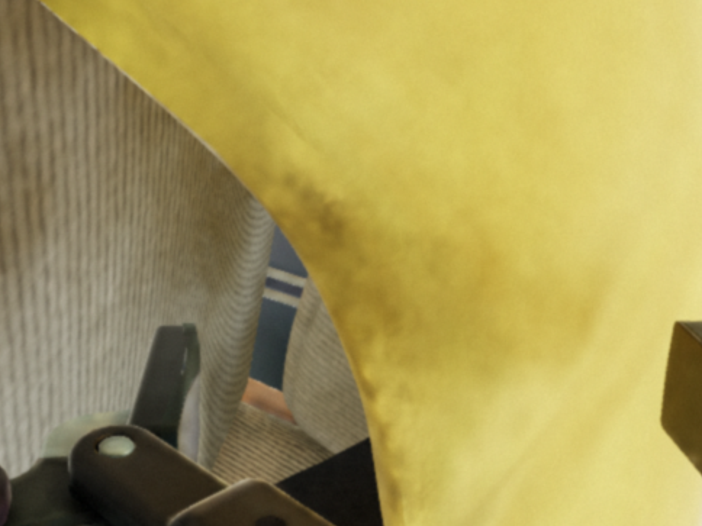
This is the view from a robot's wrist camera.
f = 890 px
Query: Can you tell me whether the spot at pixel (x=126, y=219) or the spot at pixel (x=428, y=461) is closer to the camera?
(A) the spot at pixel (x=126, y=219) (B) the spot at pixel (x=428, y=461)
Result: B
Query: Can you tell me whether the spot at pixel (x=383, y=281) or the spot at pixel (x=234, y=68) is closer to the camera?
(A) the spot at pixel (x=383, y=281) (B) the spot at pixel (x=234, y=68)
Result: B
Query: Can you tell me whether the spot at pixel (x=215, y=255) or the spot at pixel (x=150, y=135) is closer to the camera?
(A) the spot at pixel (x=150, y=135) (B) the spot at pixel (x=215, y=255)
Result: A
Query: Estimate the camera's range to the spot at pixel (x=47, y=96).
(A) 172 centimeters (B) 16 centimeters (C) 78 centimeters (D) 35 centimeters
Result: B
Query: Report the point-to-point distance between the spot at pixel (x=126, y=219) and the spot at pixel (x=150, y=135).
(A) 10 centimeters (B) 2 centimeters (C) 5 centimeters (D) 21 centimeters
Result: B
Query: How far off is the spot at pixel (x=215, y=255) from the spot at pixel (x=234, y=68)?
(A) 26 centimeters (B) 18 centimeters
Result: A
Query: Please determine how far apart the spot at pixel (x=47, y=96) and the spot at pixel (x=428, y=461) are.
(A) 5 centimeters (B) 10 centimeters (C) 1 centimeter (D) 3 centimeters
Result: B
